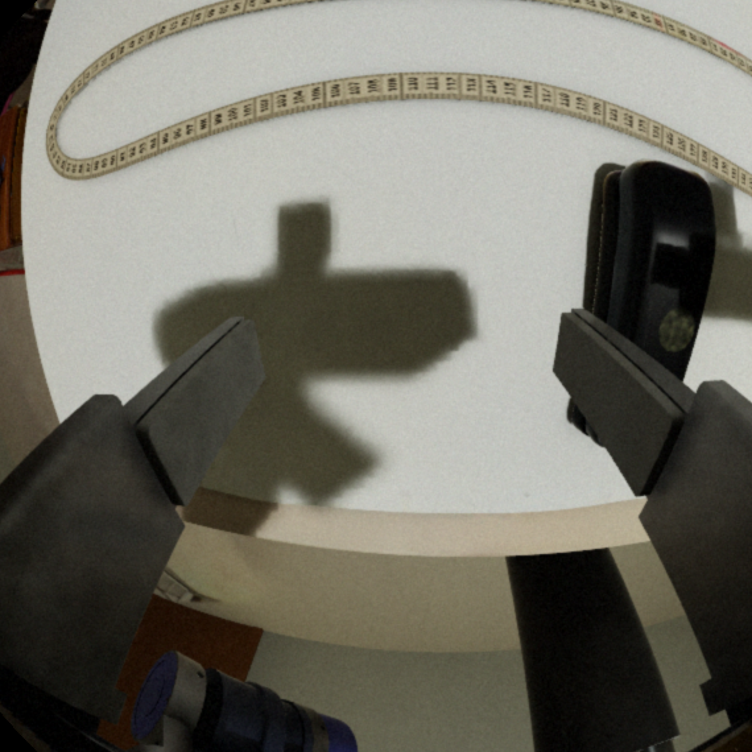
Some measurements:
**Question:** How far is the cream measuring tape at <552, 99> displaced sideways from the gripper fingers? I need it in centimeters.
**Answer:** right: 8 cm

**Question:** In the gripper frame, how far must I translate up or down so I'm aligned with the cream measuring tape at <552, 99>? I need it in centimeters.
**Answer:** up: 10 cm

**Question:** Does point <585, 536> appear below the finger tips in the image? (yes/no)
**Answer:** yes

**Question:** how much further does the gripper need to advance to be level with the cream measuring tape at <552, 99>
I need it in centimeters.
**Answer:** 11 cm

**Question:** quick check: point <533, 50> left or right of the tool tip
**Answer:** right

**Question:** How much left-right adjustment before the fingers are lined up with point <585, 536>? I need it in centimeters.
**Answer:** right: 15 cm

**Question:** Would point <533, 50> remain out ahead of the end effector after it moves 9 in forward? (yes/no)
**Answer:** no

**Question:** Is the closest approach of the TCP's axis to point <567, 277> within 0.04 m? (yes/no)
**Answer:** no

